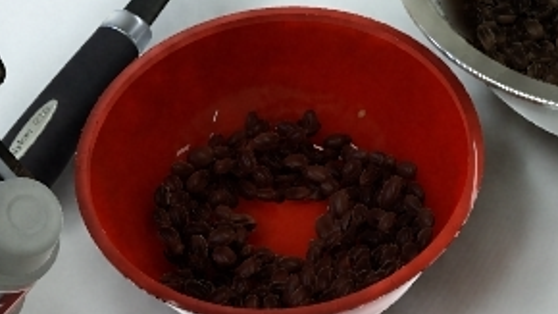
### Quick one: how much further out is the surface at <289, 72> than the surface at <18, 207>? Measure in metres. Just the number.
0.25

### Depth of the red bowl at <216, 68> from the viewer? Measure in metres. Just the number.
1.44

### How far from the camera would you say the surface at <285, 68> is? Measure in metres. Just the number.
1.45

